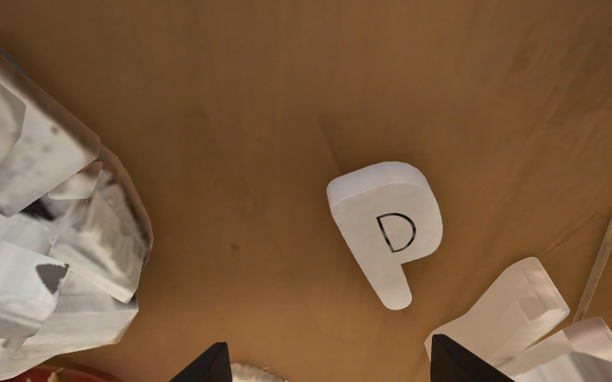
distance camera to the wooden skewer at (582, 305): 7.5in.
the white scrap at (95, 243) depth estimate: 4.3in.
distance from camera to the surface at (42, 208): 4.6in.
